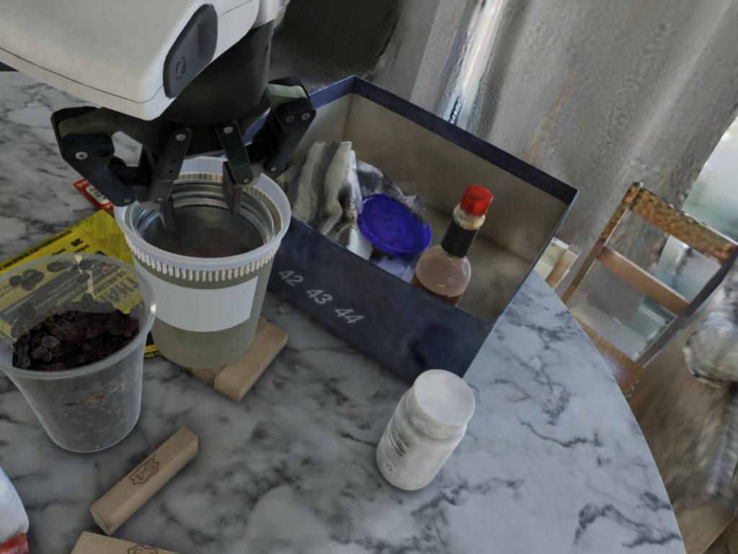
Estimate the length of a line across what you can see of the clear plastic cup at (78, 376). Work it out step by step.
Actual size ≈ 14.1 cm
Edges: (78, 251), (78, 452)
Size in pixels = 452 − 251 = 201 px
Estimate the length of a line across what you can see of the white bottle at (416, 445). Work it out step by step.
Actual size ≈ 4.9 cm
Edges: (387, 427), (443, 463)
Size in pixels = √((443 − 387)² + (463 − 427)²) = 67 px
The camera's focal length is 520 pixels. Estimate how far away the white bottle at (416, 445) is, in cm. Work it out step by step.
Depth = focal length × actual size / size in pixels = 520 × 4.9 / 67 = 38.0 cm
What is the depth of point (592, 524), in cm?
42.1
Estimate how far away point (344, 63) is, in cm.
165.6
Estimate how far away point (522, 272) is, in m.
0.63
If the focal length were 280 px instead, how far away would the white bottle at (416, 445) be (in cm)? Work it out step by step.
Depth = focal length × actual size / size in pixels = 280 × 4.9 / 67 = 20.5 cm
